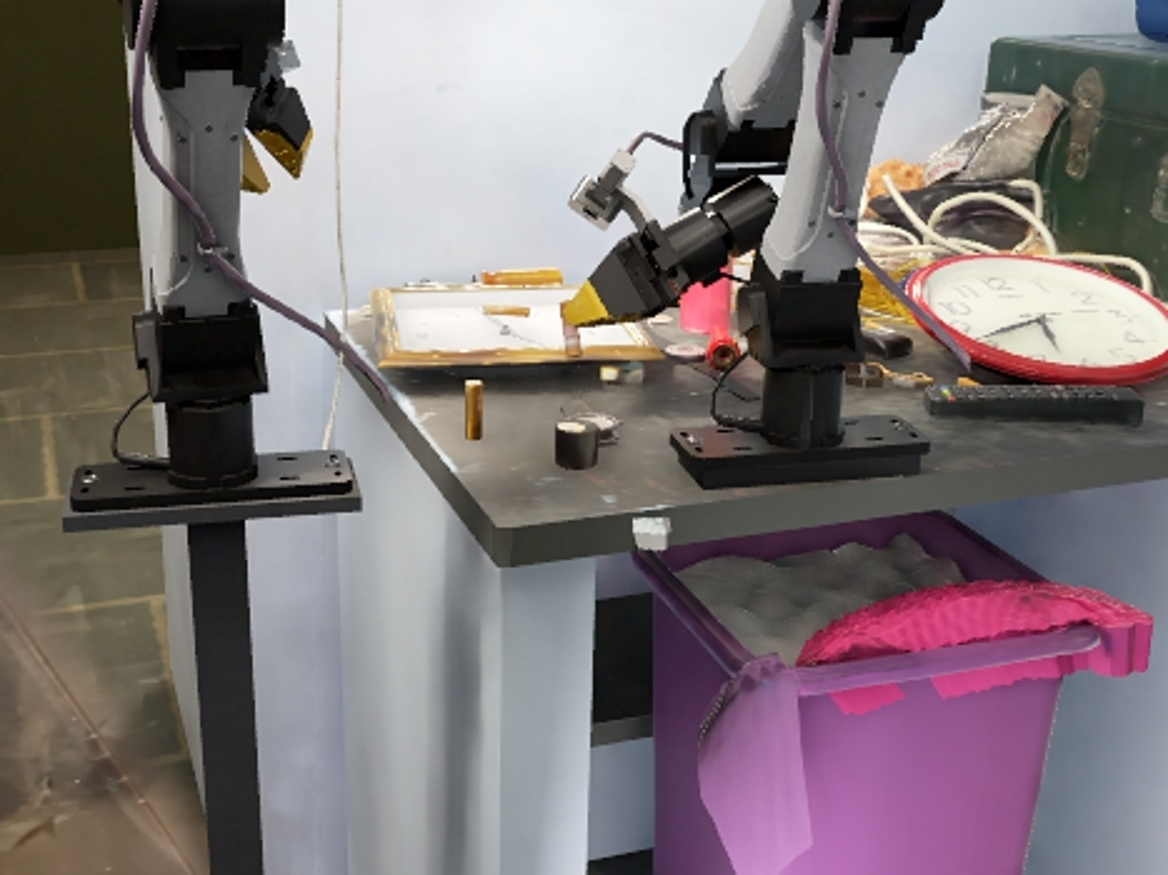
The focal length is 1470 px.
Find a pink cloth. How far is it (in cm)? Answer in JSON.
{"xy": [909, 618], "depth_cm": 121.2}
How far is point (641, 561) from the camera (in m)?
1.349
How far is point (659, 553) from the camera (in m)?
1.381
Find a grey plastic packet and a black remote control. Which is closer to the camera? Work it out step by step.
Grey plastic packet: pixel (981, 148), depth ≈ 168.0 cm
Black remote control: pixel (1031, 398), depth ≈ 128.3 cm
Compare the depths: 128.3 < 168.0
Closer to the camera: black remote control
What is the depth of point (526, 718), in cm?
114.2
